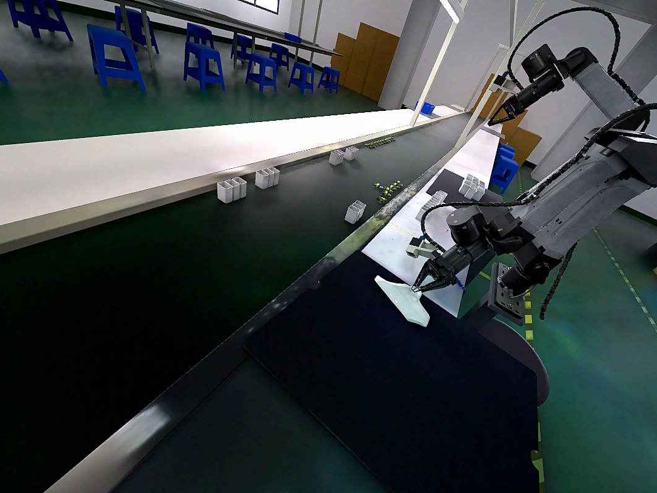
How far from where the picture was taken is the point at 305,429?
370 mm

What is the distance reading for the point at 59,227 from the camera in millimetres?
533

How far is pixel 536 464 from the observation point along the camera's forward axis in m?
1.058

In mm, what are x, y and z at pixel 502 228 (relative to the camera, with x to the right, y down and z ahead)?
(387, -41, 513)

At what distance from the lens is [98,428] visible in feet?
1.131

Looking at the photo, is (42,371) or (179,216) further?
(179,216)

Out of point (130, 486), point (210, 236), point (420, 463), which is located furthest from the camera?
point (210, 236)

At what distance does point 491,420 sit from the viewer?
1.388 ft

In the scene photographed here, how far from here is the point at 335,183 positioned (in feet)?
3.318

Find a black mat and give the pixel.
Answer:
(452,411)

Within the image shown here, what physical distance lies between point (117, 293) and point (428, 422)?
0.583m

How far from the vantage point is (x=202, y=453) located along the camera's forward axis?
1.090 feet

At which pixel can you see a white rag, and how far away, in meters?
(399, 290), 0.591 meters

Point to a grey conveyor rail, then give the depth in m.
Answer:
(135,437), 0.329 m

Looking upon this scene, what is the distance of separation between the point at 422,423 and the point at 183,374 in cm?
38.7

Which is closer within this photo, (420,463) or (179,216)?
(420,463)

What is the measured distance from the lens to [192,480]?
313mm

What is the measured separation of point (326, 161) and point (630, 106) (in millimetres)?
989

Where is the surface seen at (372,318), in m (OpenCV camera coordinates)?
(0.099, 0.154, 0.531)

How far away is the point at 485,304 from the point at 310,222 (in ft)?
1.854
